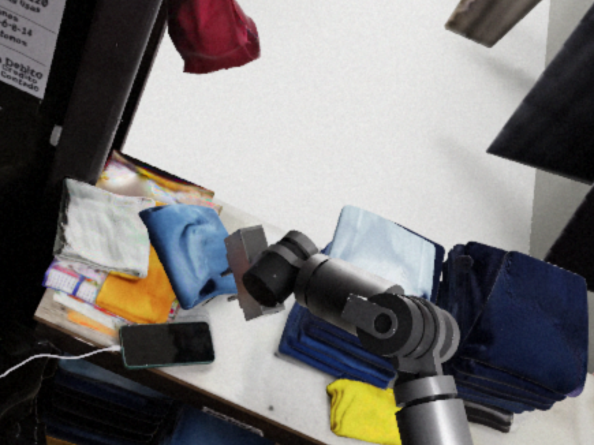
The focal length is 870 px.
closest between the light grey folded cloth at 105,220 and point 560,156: light grey folded cloth at 105,220
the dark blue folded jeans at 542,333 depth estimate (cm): 152
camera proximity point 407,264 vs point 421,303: point 421,303
